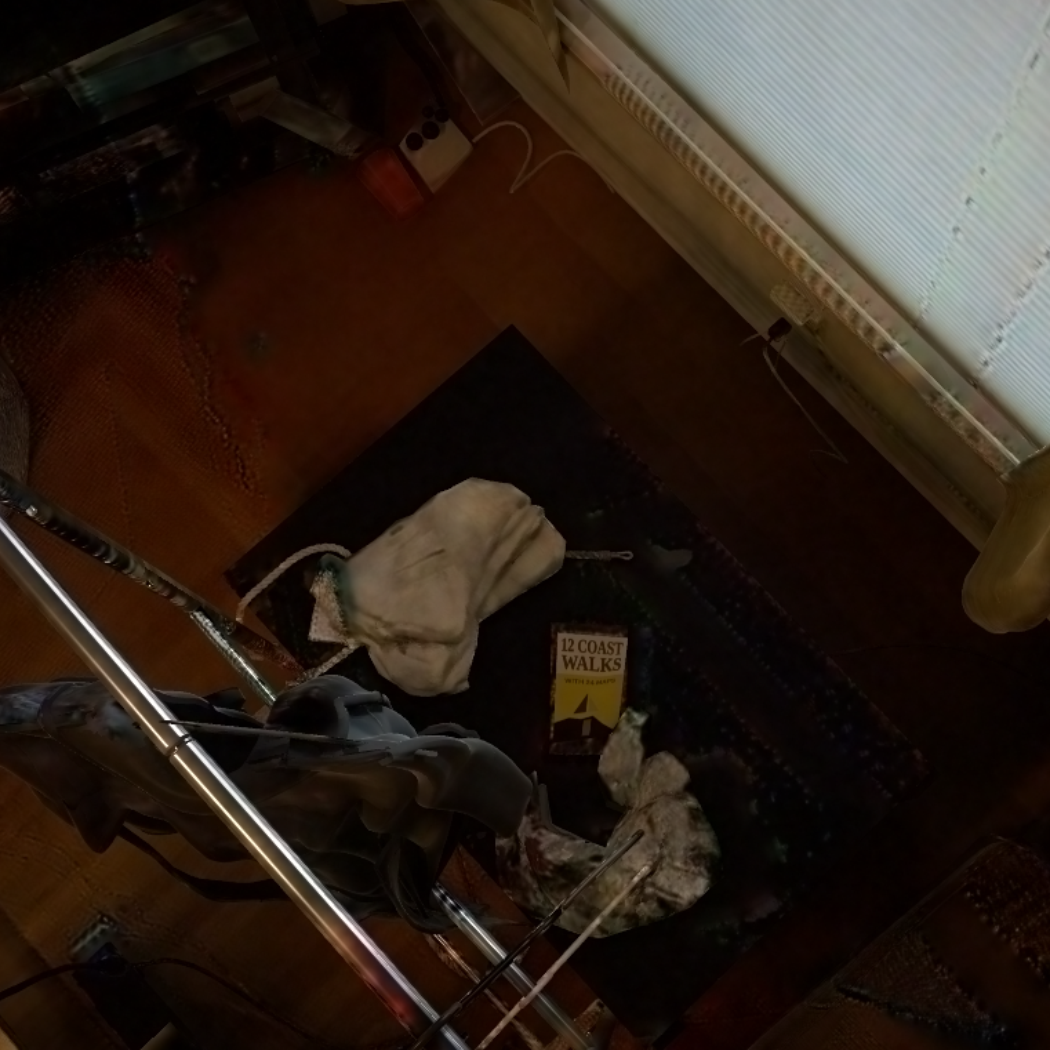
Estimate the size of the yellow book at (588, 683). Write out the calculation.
True span ≈ 18.3 cm
Edges: (587, 754), (589, 623)
Span in pixels = √((589 - 587)² + (754 - 623)²) = 131 px
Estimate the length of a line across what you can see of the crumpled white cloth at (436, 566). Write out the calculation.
True span ≈ 30.6 cm
Edges: (369, 656), (501, 482)
Span in pixels = √((501 - 369)² + (656 - 482)²) = 218 px
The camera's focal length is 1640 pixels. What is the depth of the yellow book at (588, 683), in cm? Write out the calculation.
Distance from the camera = focal length · true span / span in pixels = 1640 · 18.3 / 131 = 229.1 cm
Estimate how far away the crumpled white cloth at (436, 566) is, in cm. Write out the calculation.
Distance from the camera = focal length · true span / span in pixels = 1640 · 30.6 / 218 = 230.2 cm
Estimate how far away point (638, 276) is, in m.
2.92
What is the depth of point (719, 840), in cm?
228.7
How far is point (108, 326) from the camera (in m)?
2.87
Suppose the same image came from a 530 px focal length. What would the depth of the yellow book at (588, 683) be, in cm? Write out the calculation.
Distance from the camera = focal length · true span / span in pixels = 530 · 18.3 / 131 = 74.0 cm
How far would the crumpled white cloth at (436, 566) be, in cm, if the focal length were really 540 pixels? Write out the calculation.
Distance from the camera = focal length · true span / span in pixels = 540 · 30.6 / 218 = 75.8 cm
